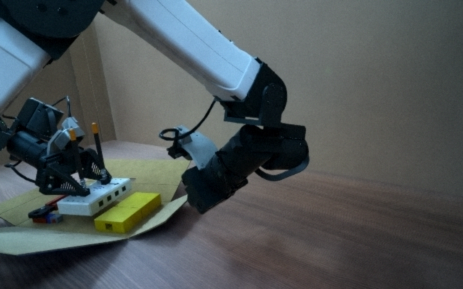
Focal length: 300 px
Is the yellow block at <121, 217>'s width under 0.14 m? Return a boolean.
true
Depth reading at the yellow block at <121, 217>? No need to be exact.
around 0.54 m
